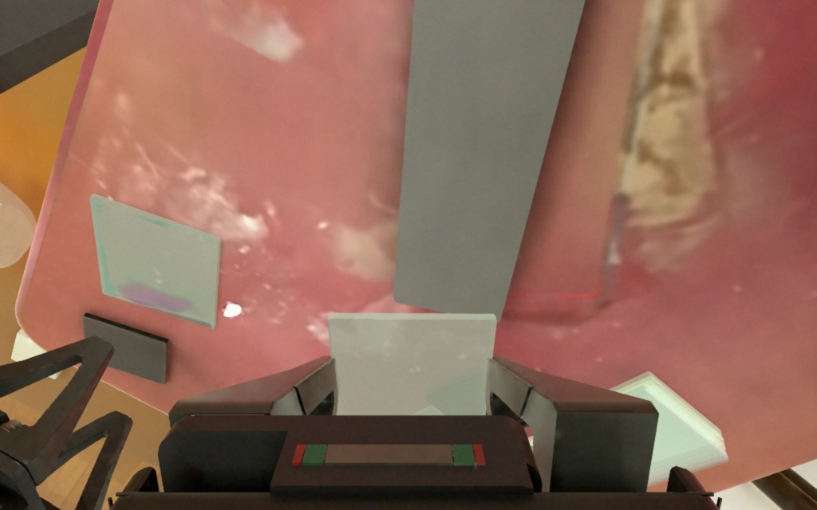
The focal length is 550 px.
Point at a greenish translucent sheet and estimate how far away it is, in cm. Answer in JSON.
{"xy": [631, 382], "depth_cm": 29.8}
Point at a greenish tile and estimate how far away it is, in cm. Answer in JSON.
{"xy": [134, 256], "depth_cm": 30.0}
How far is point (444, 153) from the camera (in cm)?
20.6
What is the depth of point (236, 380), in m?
0.366
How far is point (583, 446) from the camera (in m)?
0.111
